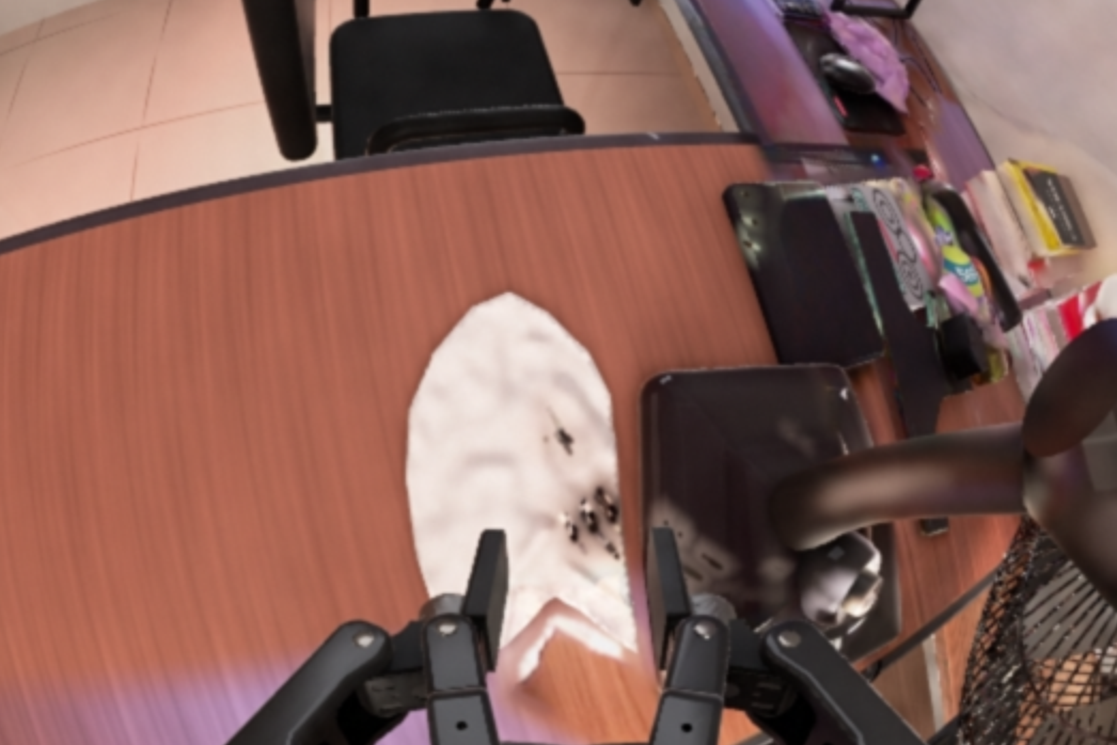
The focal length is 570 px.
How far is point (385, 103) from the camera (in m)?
1.036
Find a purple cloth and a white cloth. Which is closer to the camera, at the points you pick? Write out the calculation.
Purple cloth: at (861, 48), depth ≈ 86.4 cm
White cloth: at (490, 391), depth ≈ 51.1 cm
Compare the depths: 51.1 < 86.4
Closer to the camera: white cloth
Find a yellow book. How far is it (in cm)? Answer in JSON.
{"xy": [1036, 240], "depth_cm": 72.0}
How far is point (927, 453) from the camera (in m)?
0.303
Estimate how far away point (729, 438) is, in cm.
51.6
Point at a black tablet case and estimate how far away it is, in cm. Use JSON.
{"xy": [793, 276], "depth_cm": 63.6}
